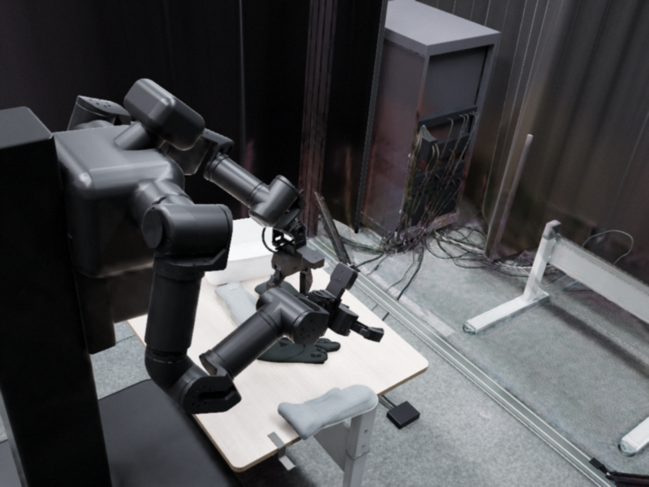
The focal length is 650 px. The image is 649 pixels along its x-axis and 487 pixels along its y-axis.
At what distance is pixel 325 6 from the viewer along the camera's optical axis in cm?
262.1

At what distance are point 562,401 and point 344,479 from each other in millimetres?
1087

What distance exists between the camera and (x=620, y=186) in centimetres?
290.3

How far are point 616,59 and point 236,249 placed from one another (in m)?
1.807

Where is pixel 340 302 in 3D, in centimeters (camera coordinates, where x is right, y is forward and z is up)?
(3.5, 148.0, -13.4)

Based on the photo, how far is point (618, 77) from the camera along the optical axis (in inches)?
108.78

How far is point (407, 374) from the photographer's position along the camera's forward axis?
167.6 cm

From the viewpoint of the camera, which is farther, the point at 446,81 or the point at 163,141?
the point at 446,81

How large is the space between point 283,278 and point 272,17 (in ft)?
5.181

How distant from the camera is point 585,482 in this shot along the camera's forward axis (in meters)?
2.197

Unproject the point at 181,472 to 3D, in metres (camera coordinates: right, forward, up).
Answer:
(-0.383, 1.734, -0.613)

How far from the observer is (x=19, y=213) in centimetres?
110.1

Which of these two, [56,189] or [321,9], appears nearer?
[56,189]

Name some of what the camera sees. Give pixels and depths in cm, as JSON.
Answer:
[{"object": "grey mitten", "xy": [345, 399], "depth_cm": 153.8}]

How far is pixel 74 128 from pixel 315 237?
1940 mm

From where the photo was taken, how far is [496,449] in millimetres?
2280

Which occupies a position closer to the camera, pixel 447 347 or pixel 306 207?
pixel 447 347

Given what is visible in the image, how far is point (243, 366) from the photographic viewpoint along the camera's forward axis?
4.224 ft
